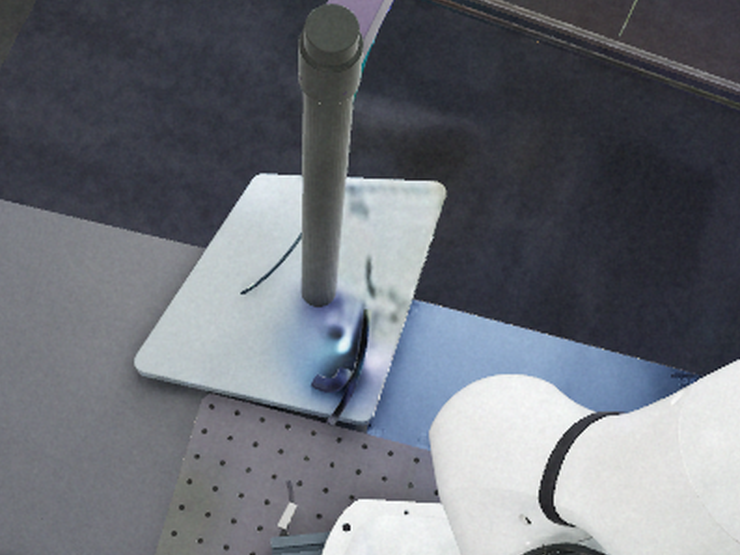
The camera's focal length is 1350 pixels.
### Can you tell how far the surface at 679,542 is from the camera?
roughly 75 cm

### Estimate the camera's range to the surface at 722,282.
roughly 218 cm

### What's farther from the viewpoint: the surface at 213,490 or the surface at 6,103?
the surface at 6,103

